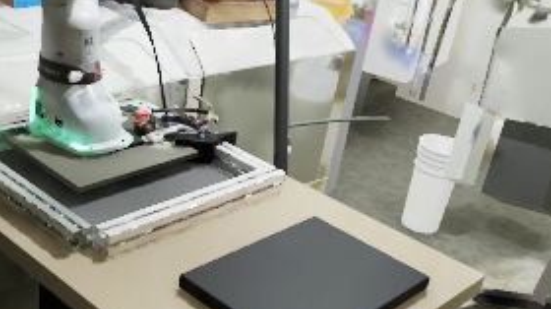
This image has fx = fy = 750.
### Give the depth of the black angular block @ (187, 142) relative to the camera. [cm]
151

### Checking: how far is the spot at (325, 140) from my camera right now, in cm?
246

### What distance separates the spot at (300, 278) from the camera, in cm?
117

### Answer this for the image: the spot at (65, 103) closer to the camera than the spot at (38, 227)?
Nope

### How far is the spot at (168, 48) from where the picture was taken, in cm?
194

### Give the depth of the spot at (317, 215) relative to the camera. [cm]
142

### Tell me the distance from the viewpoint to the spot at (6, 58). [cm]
162

